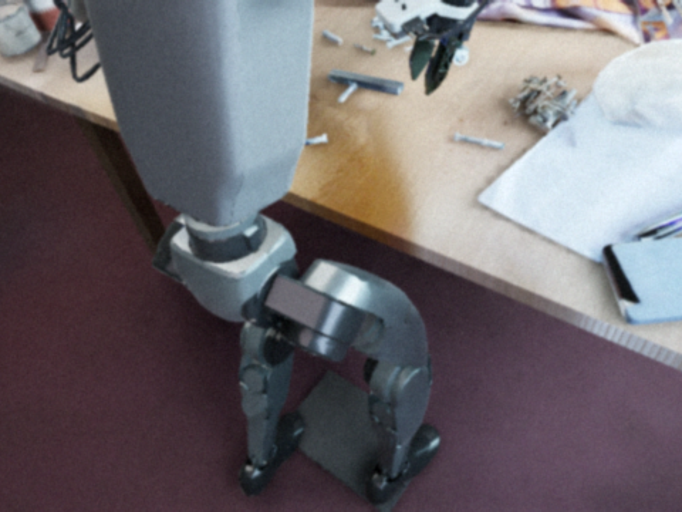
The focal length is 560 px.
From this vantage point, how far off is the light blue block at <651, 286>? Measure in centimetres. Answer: 54.0
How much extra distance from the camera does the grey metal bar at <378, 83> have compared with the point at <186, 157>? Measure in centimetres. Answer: 30.1
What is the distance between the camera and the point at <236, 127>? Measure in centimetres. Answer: 47.1
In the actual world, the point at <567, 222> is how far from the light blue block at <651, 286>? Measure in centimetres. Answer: 10.8
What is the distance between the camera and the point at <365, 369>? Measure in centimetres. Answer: 93.4
